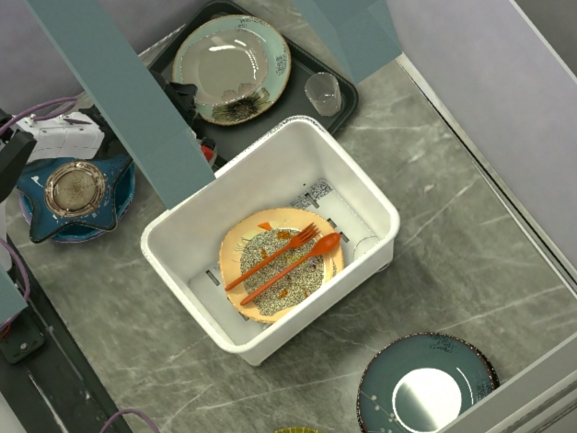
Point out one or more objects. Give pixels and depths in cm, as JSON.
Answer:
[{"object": "small gray plate", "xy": [223, 60], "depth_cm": 392.5}, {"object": "clear drinking glass", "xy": [328, 97], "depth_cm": 387.1}]

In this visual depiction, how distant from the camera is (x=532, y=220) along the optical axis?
12.250 ft

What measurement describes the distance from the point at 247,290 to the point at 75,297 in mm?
301

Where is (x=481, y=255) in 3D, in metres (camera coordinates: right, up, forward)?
(0.311, -0.062, 3.712)

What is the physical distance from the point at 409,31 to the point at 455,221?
0.32m

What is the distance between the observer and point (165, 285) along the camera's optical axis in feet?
12.47

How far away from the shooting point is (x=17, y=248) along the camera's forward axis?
3.89 metres

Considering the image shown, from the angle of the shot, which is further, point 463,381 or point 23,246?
point 23,246

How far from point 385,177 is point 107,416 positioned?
0.60 metres

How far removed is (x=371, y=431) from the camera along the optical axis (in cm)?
358.1

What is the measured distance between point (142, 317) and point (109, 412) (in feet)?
0.54

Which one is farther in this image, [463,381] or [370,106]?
[370,106]

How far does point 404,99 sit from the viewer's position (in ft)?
12.64

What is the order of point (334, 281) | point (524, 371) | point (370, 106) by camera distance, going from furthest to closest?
point (370, 106)
point (334, 281)
point (524, 371)

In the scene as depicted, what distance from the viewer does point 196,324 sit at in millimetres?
3761

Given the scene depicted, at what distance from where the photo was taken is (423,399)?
360.2 centimetres

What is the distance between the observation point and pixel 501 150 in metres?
3.58

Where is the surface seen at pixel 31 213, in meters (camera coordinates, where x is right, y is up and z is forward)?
(-0.430, 0.005, 3.868)
